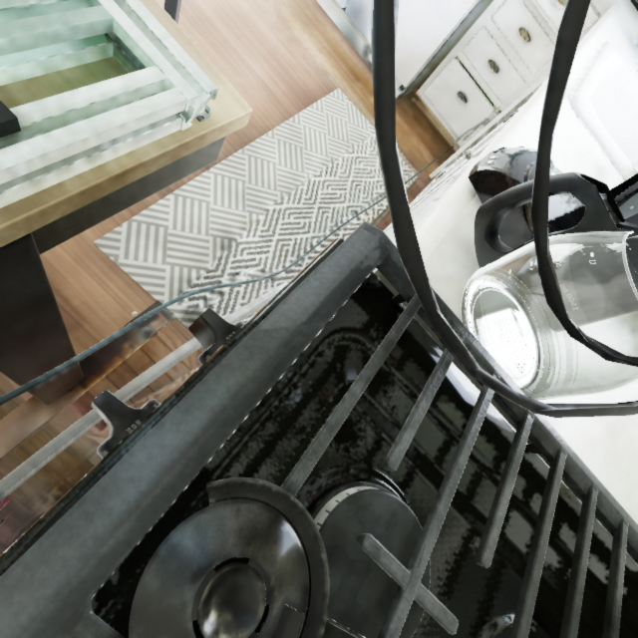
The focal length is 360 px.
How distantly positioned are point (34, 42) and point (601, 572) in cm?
68.9

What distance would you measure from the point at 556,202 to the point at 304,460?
0.455 meters

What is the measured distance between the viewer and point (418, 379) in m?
0.326

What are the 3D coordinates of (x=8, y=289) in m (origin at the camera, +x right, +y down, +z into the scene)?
(-0.281, -0.027, 0.327)

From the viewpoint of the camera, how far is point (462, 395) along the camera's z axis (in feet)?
1.132

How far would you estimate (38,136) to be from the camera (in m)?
0.249

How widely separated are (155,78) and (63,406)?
78.5cm

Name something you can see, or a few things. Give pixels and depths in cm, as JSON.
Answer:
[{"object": "white cabinet", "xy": [547, 47], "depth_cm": 167.7}, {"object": "stove", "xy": [52, 587], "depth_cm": 14.6}]

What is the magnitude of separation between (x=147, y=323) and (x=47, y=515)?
0.843m

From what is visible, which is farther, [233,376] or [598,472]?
[598,472]

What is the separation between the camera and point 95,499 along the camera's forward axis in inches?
6.53

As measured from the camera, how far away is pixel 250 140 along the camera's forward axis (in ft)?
4.921

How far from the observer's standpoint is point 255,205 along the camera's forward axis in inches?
55.24

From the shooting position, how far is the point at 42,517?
0.600 feet

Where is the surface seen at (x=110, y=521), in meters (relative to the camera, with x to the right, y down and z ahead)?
(-0.093, 0.091, 0.162)

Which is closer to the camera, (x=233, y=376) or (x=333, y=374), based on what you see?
(x=233, y=376)

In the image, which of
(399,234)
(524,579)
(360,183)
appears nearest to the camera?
(399,234)

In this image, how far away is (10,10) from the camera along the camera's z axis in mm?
272
